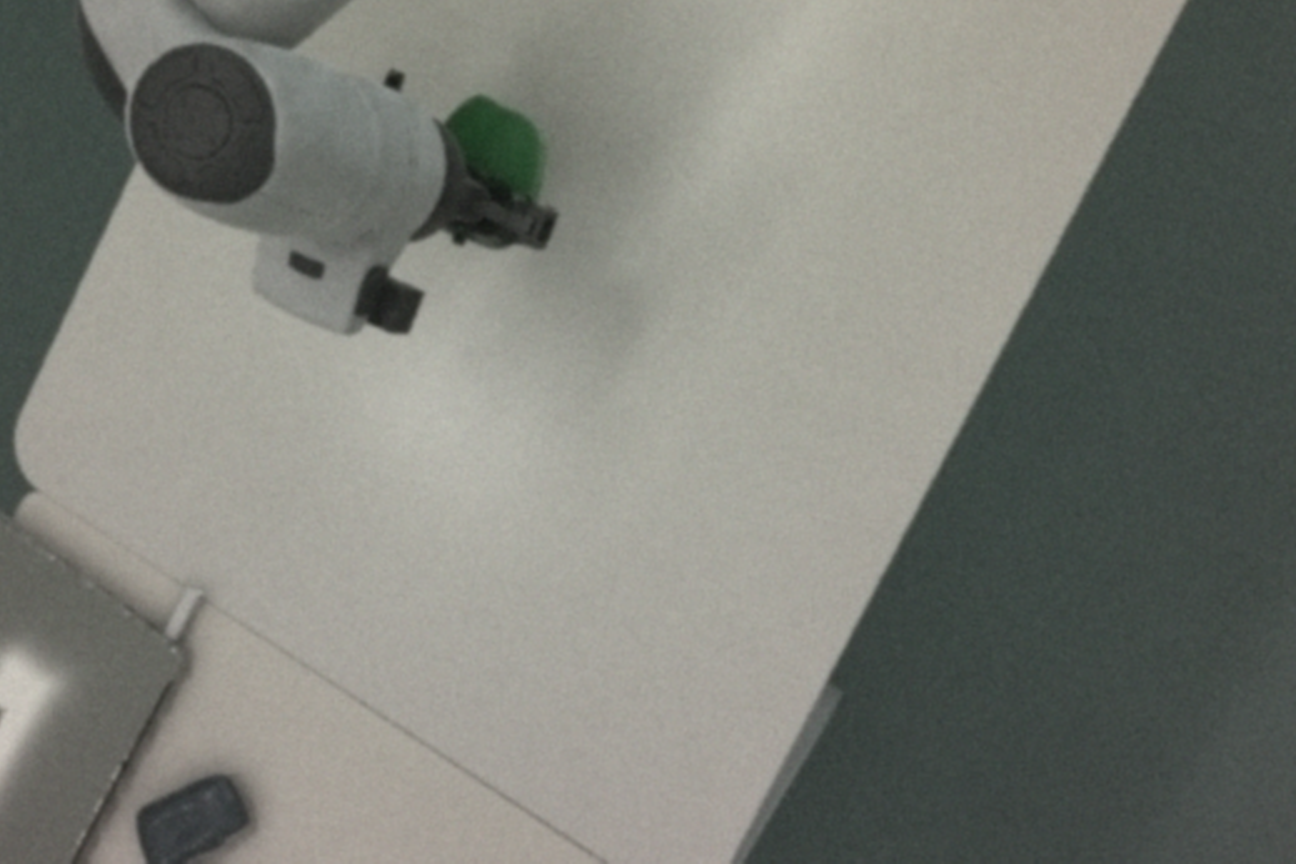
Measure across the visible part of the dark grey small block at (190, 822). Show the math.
Real size: about 4.8 cm
Edge pixels: (174, 789), (205, 853)
Size in the image = sqrt((205 - 174)^2 + (853 - 789)^2) = 71 px
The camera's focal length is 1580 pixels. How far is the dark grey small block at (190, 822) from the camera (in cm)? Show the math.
Distance from the camera = focal length * real size / size in the image = 1580 * 4.8 / 71 = 106.8 cm
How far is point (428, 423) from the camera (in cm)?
107.4
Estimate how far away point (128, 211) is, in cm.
115.3
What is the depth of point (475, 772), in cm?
105.2
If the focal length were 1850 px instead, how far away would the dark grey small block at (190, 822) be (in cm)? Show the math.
Distance from the camera = focal length * real size / size in the image = 1850 * 4.8 / 71 = 125.1 cm
